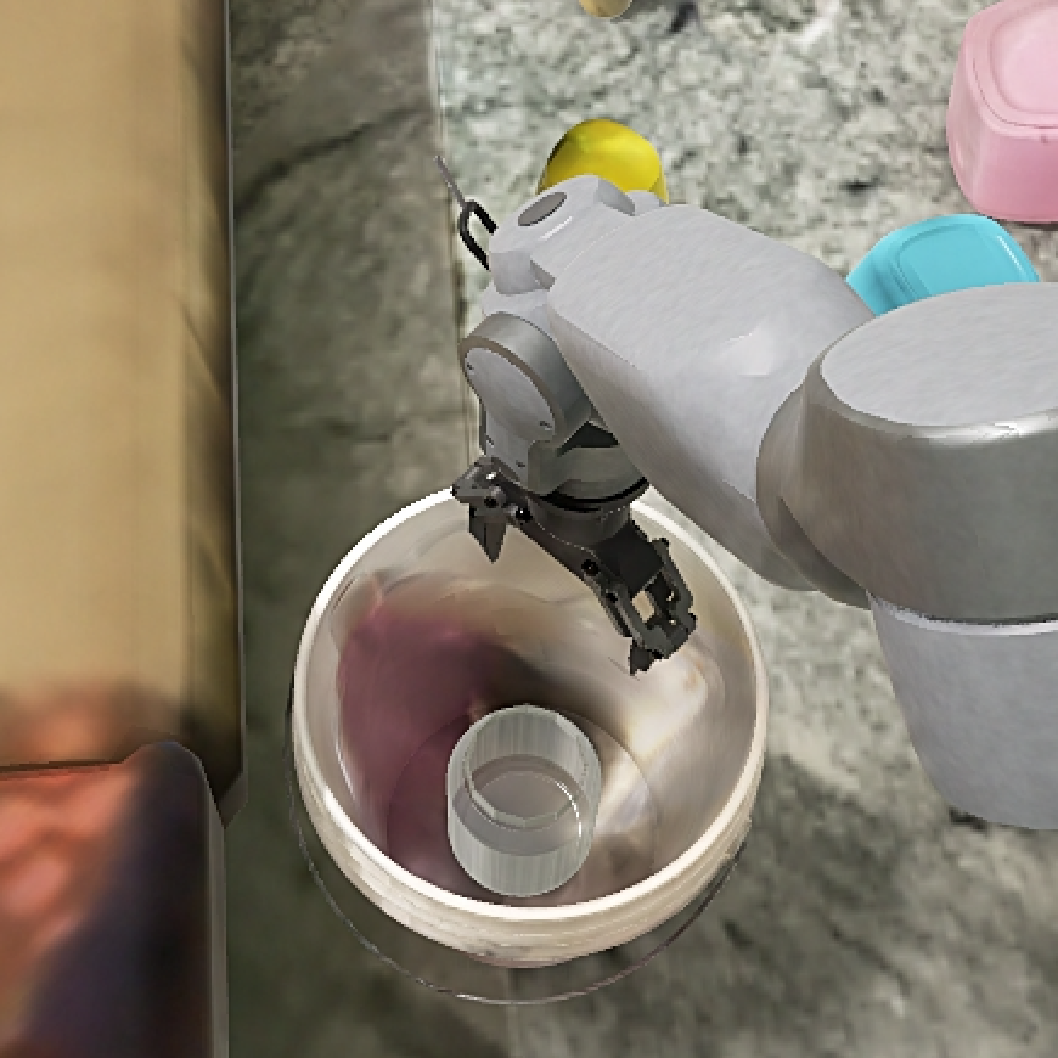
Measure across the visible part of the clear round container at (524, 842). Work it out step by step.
True span ≈ 9.0 cm
Edge pixels: (447, 801), (600, 801)
Span in the image = 600 - 447 = 153 px
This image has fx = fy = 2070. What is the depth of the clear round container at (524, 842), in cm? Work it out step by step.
Depth = focal length · true span / span in the image = 2070 · 9.0 / 153 = 121.8 cm
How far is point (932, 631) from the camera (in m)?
0.479
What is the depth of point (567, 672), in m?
1.313
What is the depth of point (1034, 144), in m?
1.452
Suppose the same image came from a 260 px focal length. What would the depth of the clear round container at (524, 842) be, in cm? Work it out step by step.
Depth = focal length · true span / span in the image = 260 · 9.0 / 153 = 15.3 cm
